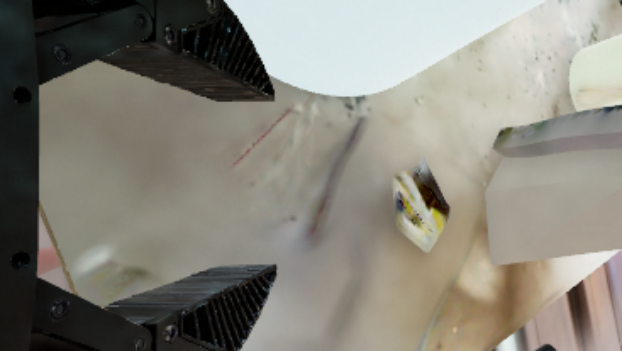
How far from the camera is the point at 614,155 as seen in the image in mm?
207

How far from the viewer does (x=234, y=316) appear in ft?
0.524

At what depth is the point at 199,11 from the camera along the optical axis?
144 mm

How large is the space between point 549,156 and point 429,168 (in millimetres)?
79

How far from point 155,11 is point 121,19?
14 millimetres

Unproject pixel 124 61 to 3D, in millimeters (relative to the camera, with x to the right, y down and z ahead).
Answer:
(-51, -34, 146)

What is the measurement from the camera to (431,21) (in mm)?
164

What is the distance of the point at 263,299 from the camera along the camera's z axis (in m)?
0.179

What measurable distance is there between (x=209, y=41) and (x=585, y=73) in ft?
1.025

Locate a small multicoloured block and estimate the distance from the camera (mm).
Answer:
[427, 221], 267 mm

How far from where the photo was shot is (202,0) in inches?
5.72

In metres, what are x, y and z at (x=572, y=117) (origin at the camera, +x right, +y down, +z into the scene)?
(0.158, -0.035, 0.236)

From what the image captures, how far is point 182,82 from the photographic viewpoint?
166 millimetres

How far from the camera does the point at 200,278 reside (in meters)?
0.174
